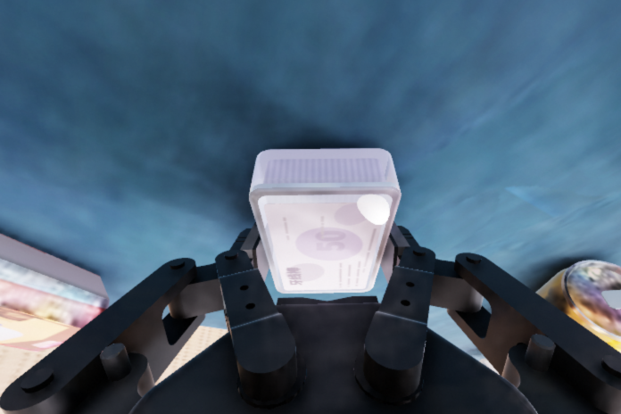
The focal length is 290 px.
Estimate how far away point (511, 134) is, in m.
0.12
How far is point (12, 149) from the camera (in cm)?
12.0
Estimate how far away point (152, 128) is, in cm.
11.4
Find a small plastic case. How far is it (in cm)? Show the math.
Position in the image: (293, 207)
Endpoints: (256, 221), (394, 220)
Size in the image = sqrt((394 - 256)**2 + (221 - 220)**2) = 138 px
True size ~ 5.7 cm
Distance from the camera = focal length * true size / size in the image = 290 * 5.7 / 138 = 12.0 cm
